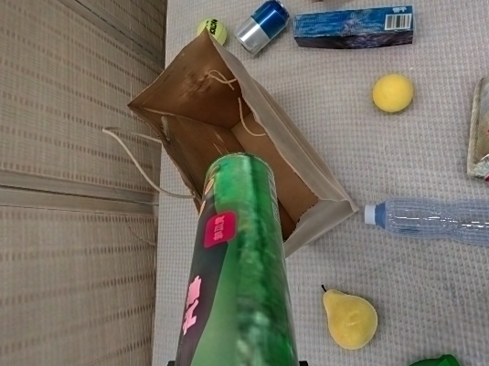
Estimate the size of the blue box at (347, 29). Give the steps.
Actual size ≈ 20.6 cm
Endpoints: (293, 34), (413, 25)
Apparent size = √((413 − 293)² + (34 − 25)²) = 120 px
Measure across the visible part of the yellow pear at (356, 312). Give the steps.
Actual size ≈ 7.1 cm
Endpoints: (328, 319), (374, 309)
Apparent size = √((374 − 328)² + (319 − 309)²) = 47 px
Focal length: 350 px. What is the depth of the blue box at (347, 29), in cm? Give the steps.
Depth = focal length × actual size / apparent size = 350 × 20.6 / 120 = 60.1 cm
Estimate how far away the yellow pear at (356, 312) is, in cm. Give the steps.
Depth = focal length × actual size / apparent size = 350 × 7.1 / 47 = 52.9 cm
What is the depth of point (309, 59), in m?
0.695
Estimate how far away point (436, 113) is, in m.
0.582
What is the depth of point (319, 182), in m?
0.430
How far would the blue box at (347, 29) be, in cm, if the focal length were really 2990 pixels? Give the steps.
Depth = focal length × actual size / apparent size = 2990 × 20.6 / 120 = 513.3 cm
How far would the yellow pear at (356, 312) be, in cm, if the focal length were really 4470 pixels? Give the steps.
Depth = focal length × actual size / apparent size = 4470 × 7.1 / 47 = 675.3 cm
